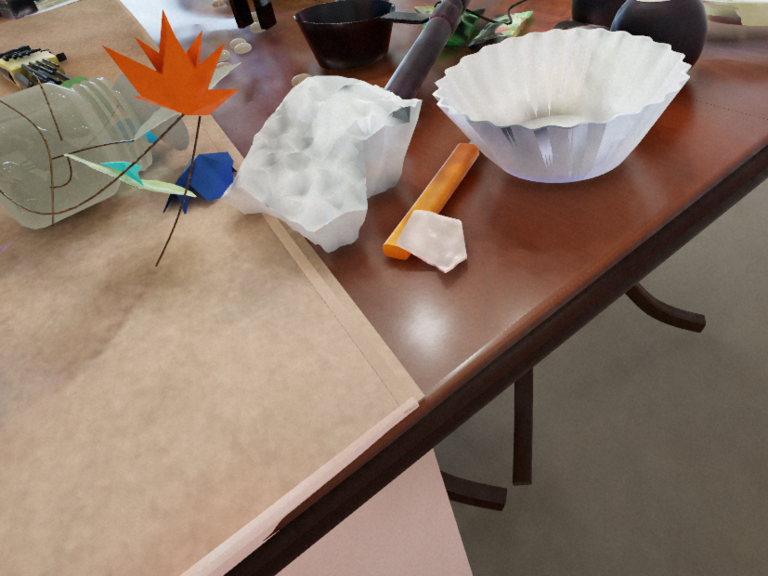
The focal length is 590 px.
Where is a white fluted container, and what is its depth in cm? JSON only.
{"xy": [579, 121], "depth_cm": 40.9}
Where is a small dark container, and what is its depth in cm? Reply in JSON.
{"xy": [330, 33], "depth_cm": 52.5}
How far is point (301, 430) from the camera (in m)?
0.25
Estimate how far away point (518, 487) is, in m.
1.06
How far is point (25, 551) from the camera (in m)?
0.22
